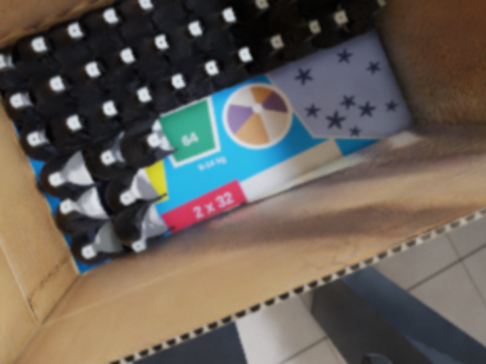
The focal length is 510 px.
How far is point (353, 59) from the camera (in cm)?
59.0
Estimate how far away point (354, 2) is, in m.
0.559
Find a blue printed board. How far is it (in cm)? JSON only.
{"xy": [236, 126], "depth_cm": 59.2}
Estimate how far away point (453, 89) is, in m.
0.490
